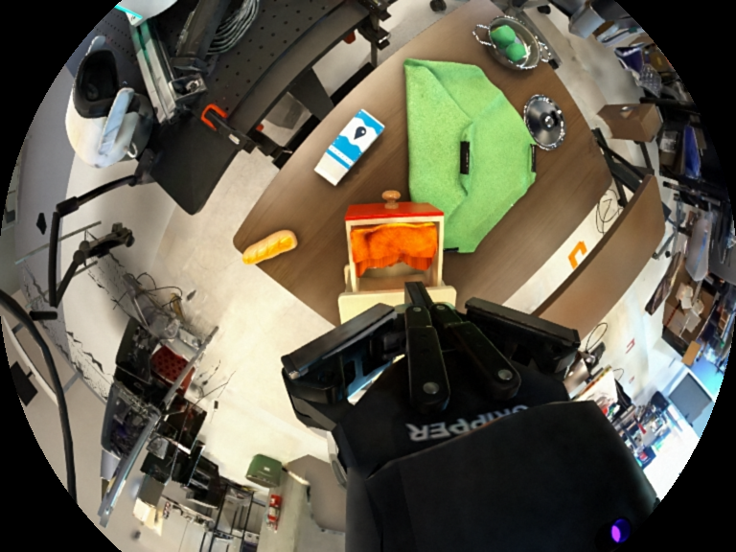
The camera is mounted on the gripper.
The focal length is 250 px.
### The silver lid @ [548, 123] — depth? Tell me briefly.
The depth of the silver lid @ [548, 123] is 29.0 centimetres.

### What's the depth to the point at [466, 51]? Use a full sentence.
The point at [466, 51] lies at roughly 26.2 centimetres from the camera.

### Which has more distance from the camera: the blue white milk carton @ [356, 139] or the bread loaf @ [274, 248]? Use a full sentence.
Between the bread loaf @ [274, 248] and the blue white milk carton @ [356, 139], the more distant from the lens is the bread loaf.

### is the green cloth @ [462, 152] closer than 20 centimetres to the camera
(yes/no)
no

### Measure the straight-line distance from the bread loaf @ [274, 248] to the green cloth @ [462, 152]. Use a full sentence.
The direct distance between the bread loaf @ [274, 248] and the green cloth @ [462, 152] works out to 31.6 centimetres.

### Can you tell if the point at [223, 39] is more than 49 centimetres away from the camera? (yes/no)
no

### Measure the silver lid @ [548, 123] to the blue white milk carton @ [356, 139], straight line. Use a full sentence.
Between the silver lid @ [548, 123] and the blue white milk carton @ [356, 139], the distance is 32.1 centimetres.

### Determine whether the point at [528, 43] is positioned farther from the camera than the point at [332, 70]. (yes/no)
no

